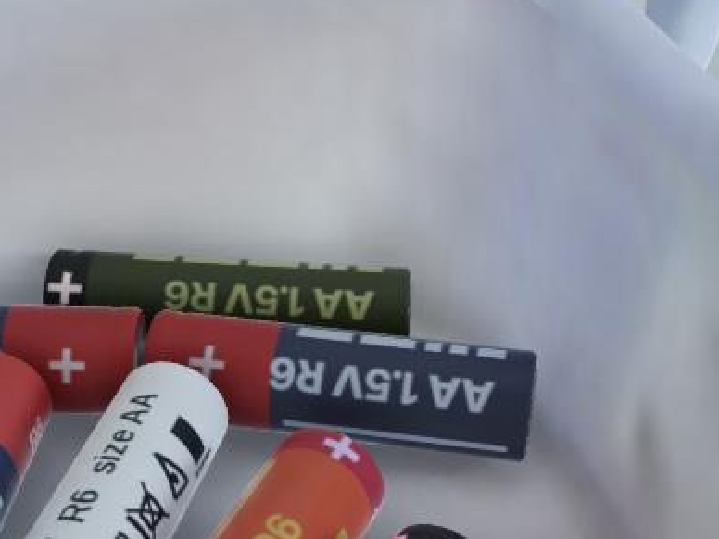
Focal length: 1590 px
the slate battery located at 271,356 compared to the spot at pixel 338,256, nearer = The slate battery located at 271,356
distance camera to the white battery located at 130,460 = 177 mm
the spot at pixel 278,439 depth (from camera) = 206 mm
